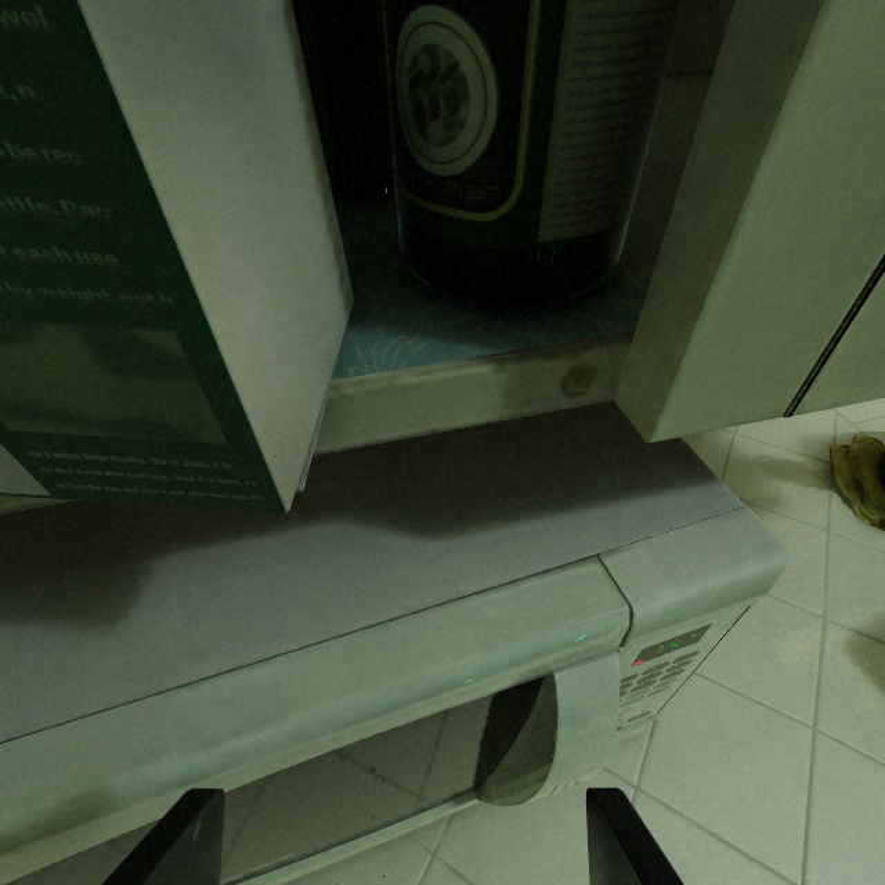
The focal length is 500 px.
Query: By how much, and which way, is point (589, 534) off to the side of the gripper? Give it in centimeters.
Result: right 7.0cm
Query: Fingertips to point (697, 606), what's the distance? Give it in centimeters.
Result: ~15.2cm
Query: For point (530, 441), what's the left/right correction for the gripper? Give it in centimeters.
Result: right 5.2cm
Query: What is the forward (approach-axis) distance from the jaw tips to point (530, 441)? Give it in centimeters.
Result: ~13.9cm
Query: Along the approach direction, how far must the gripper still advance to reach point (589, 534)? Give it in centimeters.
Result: ~10.5cm
